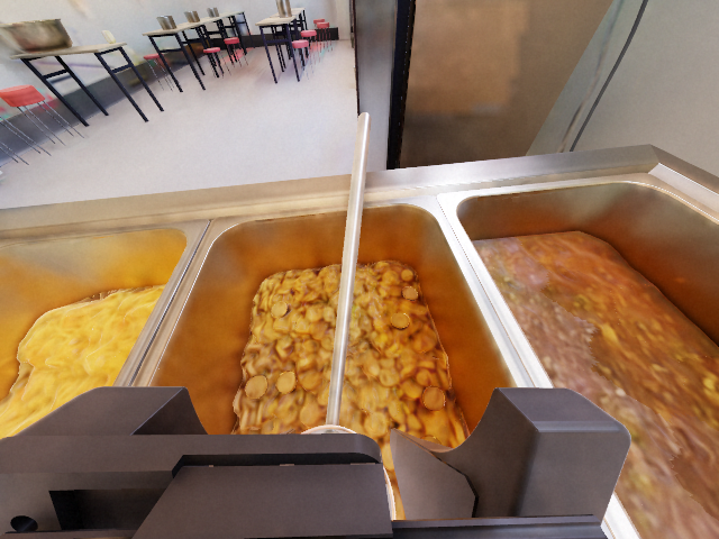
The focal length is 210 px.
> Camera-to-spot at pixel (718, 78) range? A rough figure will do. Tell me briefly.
About 44 centimeters.
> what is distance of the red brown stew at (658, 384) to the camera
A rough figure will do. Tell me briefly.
Roughly 24 centimeters from the viewpoint.
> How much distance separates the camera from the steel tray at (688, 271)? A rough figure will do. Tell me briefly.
Roughly 28 centimeters from the viewpoint.
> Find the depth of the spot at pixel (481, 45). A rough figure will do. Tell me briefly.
47 centimeters from the camera.
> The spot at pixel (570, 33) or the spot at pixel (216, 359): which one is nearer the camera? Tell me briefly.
The spot at pixel (216, 359), by the look of it.
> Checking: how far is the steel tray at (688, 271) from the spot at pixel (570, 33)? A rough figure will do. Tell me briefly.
approx 56 centimeters
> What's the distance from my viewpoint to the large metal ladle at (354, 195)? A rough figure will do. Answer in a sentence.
The depth is 29 centimeters.
